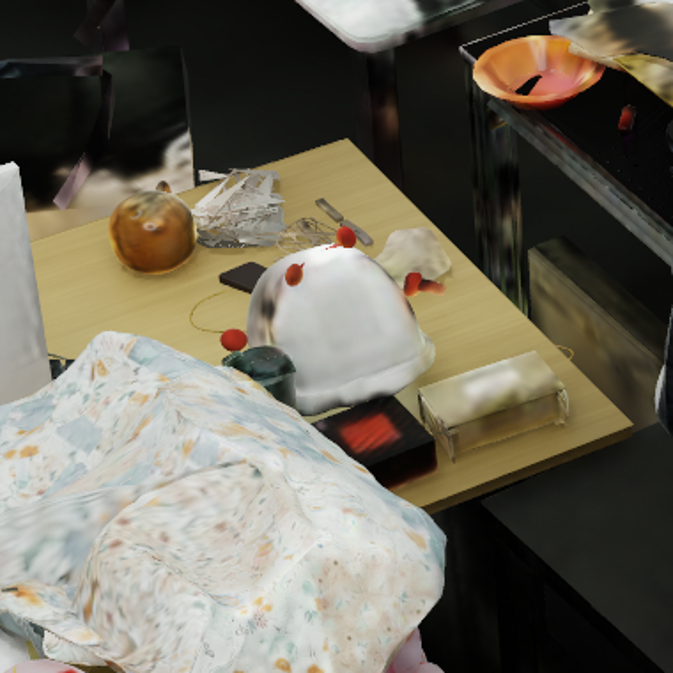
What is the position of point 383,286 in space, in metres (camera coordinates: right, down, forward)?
(0.056, -0.061, 4.265)

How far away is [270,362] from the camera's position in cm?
424.2

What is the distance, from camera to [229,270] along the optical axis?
15.127 feet

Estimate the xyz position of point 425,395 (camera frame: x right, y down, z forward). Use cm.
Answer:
(10.9, 7.2, 431.1)

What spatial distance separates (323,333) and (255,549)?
2.739ft

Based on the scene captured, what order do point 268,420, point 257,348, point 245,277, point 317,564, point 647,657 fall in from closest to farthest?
point 317,564
point 268,420
point 647,657
point 257,348
point 245,277

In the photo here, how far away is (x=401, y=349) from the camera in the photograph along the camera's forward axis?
4283mm

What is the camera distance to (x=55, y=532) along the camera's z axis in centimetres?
358.0

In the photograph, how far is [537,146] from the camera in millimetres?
4798

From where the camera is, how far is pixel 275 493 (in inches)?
137.95

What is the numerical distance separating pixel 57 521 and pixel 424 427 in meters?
0.777

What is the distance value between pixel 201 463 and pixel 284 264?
743 millimetres

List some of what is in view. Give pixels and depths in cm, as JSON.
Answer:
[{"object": "floral blanket", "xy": [259, 555], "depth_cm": 346.7}, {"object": "beige rectangular box", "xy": [519, 394], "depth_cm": 429.9}, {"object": "white dome", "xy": [353, 342], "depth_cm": 428.2}]

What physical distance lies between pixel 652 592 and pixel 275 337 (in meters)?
0.566

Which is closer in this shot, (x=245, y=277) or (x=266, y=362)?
(x=266, y=362)

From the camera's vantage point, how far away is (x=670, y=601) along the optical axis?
407.3 centimetres

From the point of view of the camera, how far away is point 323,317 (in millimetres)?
4275

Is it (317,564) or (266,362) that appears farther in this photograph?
(266,362)
